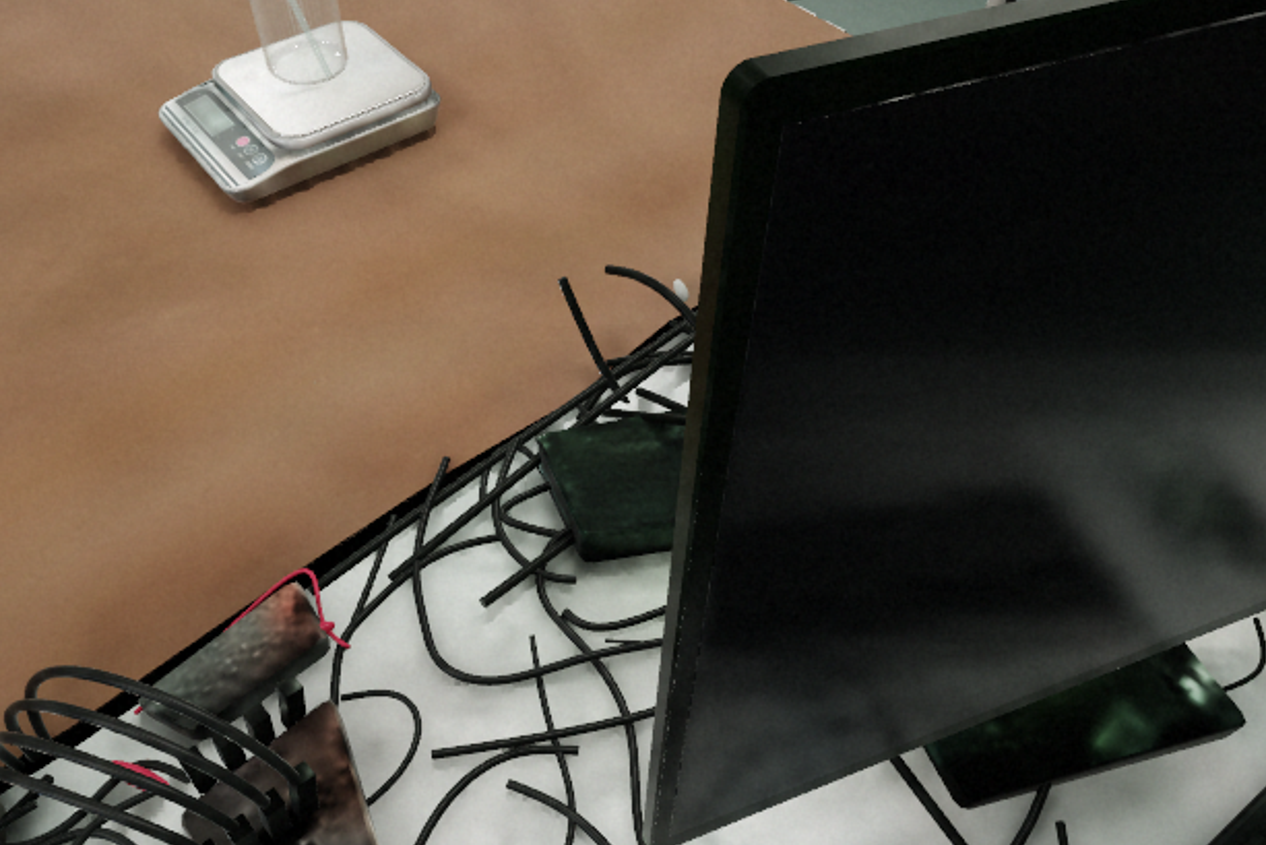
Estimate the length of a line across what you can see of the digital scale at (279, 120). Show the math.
Actual size ≈ 20.1 cm
Opposite edges: (187, 151), (410, 60)
Size in pixels = √((410 − 187)² + (151 − 60)²) = 241 px
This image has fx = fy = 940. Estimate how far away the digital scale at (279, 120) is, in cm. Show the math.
Distance = focal length × actual size ÷ size in pixels = 940 × 20.1 ÷ 241 = 78.4 cm
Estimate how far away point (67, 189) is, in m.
0.763
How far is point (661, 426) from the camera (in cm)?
59.7
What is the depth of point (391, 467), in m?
0.604
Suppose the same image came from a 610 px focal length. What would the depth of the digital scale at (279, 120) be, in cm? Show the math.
Distance = focal length × actual size ÷ size in pixels = 610 × 20.1 ÷ 241 = 50.9 cm
